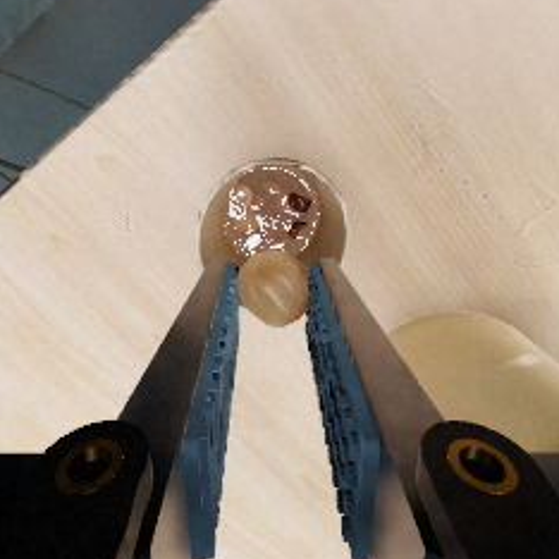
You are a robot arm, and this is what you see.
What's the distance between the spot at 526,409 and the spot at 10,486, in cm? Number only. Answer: 21.1
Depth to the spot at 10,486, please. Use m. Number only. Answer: 0.042
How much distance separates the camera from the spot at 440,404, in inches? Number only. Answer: 8.6
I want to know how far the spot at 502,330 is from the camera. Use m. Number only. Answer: 0.261
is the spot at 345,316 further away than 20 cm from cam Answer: Nope.
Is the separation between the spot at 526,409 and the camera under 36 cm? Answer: Yep.
